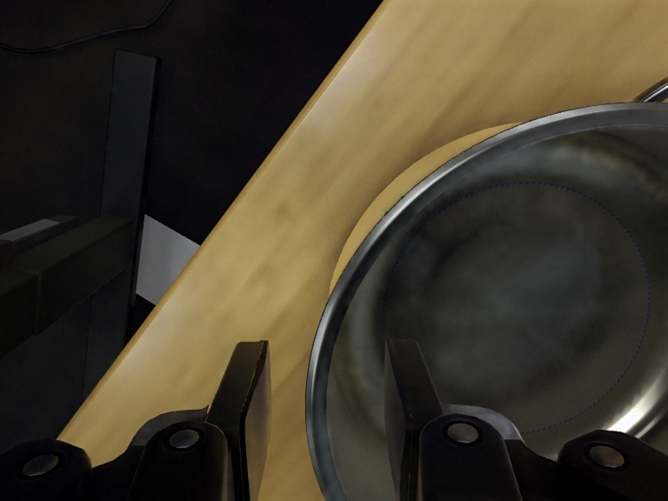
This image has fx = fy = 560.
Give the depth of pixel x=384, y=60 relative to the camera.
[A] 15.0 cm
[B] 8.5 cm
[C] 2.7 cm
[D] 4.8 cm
[A] 15.0 cm

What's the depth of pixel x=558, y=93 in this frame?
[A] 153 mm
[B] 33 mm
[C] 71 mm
[A] 153 mm

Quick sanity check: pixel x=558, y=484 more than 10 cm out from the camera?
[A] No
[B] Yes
[A] No

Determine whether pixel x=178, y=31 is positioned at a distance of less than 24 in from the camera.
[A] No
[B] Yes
[A] No

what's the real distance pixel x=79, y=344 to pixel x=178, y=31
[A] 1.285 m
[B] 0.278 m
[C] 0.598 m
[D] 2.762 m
[C] 0.598 m

